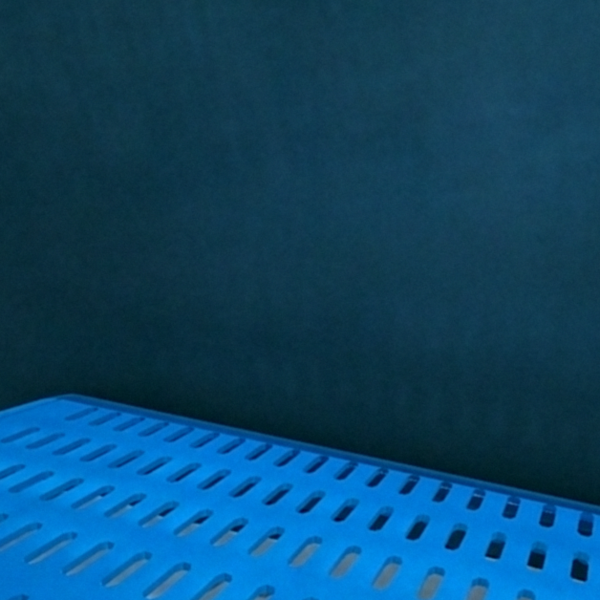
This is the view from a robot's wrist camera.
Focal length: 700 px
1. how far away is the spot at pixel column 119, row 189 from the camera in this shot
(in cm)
approximately 17.0 centimeters
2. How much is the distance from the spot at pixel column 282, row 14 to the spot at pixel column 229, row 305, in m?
approximately 0.065 meters
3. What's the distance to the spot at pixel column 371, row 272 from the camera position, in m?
approximately 0.150 meters
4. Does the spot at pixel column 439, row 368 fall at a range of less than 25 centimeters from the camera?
yes
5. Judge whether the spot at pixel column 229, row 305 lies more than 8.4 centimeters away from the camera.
yes
